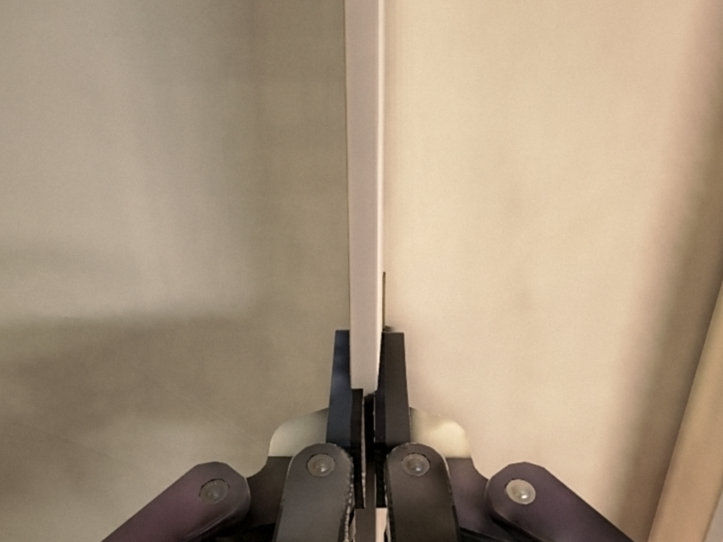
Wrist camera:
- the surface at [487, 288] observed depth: 6 in
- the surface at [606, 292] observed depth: 6 in
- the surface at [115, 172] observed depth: 8 in
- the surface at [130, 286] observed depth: 8 in
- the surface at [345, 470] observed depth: 4 in
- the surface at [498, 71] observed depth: 5 in
